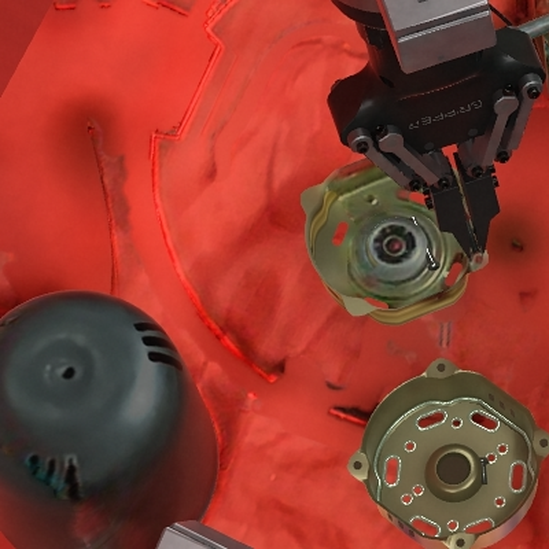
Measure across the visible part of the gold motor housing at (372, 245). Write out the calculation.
True size ~ 8.7 cm
Opposite edges: (303, 190), (447, 305)
Size in the image = sqrt((447 - 303)**2 + (305 - 190)**2) = 184 px
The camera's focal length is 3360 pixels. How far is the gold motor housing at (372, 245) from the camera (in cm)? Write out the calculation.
Distance = focal length * true size / size in the image = 3360 * 8.7 / 184 = 158.9 cm
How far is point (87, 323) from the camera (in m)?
1.47
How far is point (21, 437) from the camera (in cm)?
145.2
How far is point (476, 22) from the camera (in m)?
1.30
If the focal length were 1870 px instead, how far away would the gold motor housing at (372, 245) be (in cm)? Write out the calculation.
Distance = focal length * true size / size in the image = 1870 * 8.7 / 184 = 88.4 cm
